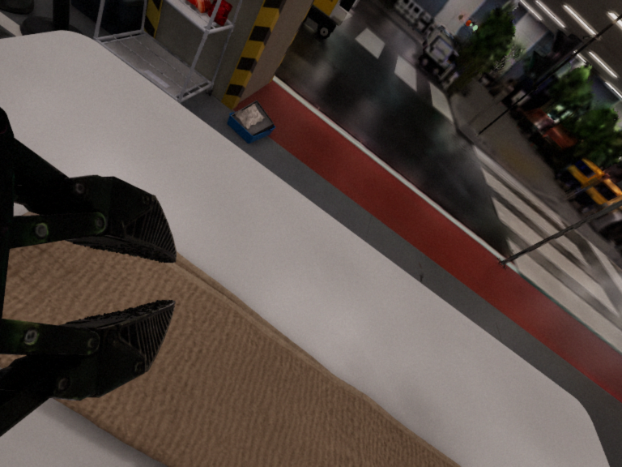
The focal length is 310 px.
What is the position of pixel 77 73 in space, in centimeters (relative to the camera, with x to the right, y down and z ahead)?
(-33.2, -22.6, 41.0)

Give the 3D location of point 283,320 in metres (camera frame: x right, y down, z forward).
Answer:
(-0.037, 0.107, 0.381)

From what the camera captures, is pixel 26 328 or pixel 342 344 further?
pixel 342 344

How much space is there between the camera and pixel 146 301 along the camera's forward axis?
0.940ft

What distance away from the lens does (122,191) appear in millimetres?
125

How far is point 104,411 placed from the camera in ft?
0.73

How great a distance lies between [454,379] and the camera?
1.660ft

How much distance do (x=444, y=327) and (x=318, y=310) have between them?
0.27 m

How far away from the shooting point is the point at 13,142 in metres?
0.06

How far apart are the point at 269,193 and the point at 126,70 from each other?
29.8 cm

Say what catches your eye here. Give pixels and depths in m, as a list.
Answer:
- crumpled paper (249, 119): 1.939 m
- rack (169, 79): 1.731 m

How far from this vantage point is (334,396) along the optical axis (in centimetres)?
35.4

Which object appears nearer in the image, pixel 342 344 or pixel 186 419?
pixel 186 419

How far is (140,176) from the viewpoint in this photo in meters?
0.38

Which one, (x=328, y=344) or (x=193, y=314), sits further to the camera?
(x=328, y=344)

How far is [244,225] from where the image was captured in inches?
16.96

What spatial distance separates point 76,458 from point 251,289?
0.705 feet

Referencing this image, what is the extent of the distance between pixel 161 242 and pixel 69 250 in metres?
0.18
